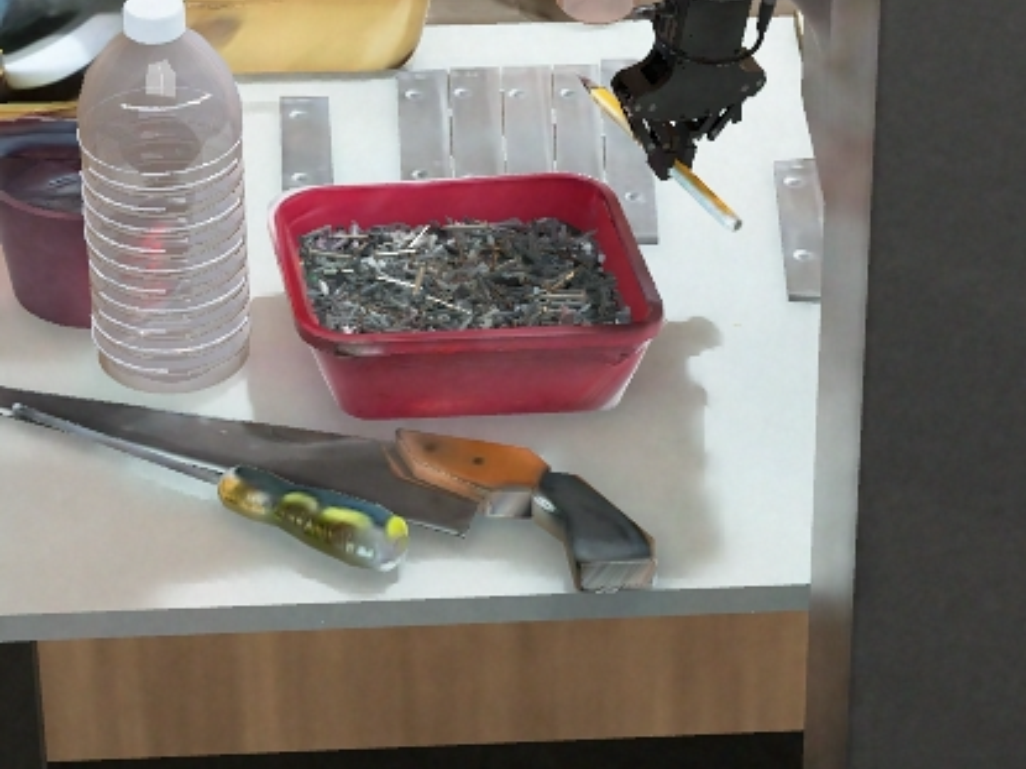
The real width of the large clear water bottle at pixel x=174, y=184 is roughly 9 centimetres.
The yellow pencil at pixel x=708, y=199 lies at a distance from the large clear water bottle at pixel x=174, y=184 of about 30 centimetres.
The distance from the camera to the yellow pencil at pixel x=708, y=199 comes out to 254 centimetres.
